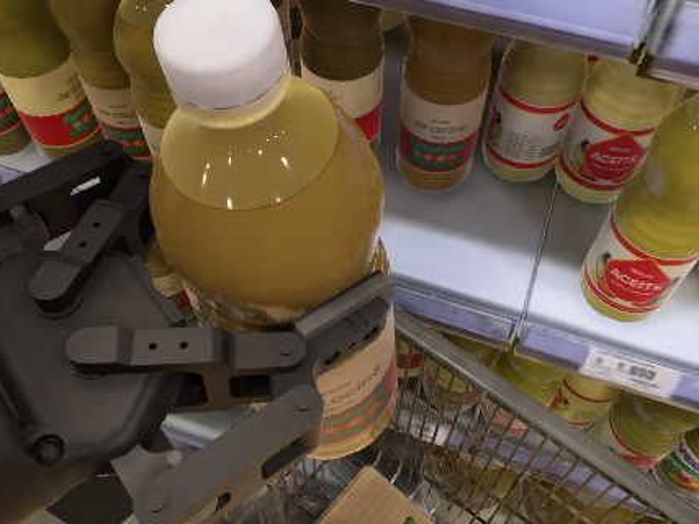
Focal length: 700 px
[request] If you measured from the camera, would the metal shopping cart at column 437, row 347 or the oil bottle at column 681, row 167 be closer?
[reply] the oil bottle
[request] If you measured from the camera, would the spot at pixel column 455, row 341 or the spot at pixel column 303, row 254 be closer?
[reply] the spot at pixel column 303, row 254
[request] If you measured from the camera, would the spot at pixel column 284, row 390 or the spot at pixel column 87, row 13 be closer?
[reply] the spot at pixel column 284, row 390
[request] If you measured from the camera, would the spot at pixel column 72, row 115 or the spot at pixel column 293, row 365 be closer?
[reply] the spot at pixel column 293, row 365
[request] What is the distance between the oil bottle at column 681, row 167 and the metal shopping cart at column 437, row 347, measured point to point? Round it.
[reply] 22 centimeters
